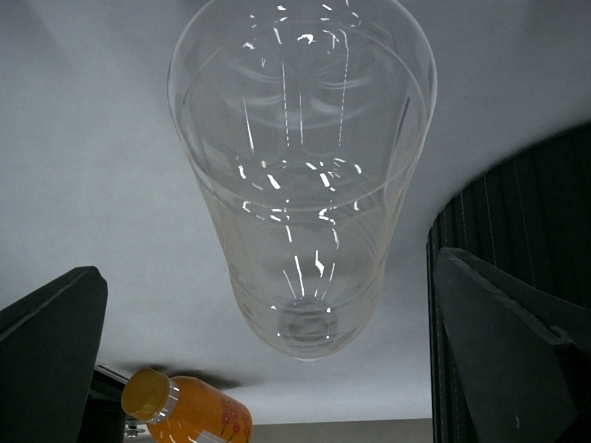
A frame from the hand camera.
What's the range from the camera to pixel (131, 162)? No need to be exact. Answer: 22 centimeters.
In this picture, how far from the camera is pixel (11, 297)? No need to be exact. Answer: 35 centimeters.
Report the depth value at pixel (165, 422). No need to be exact. Answer: 50 centimeters.
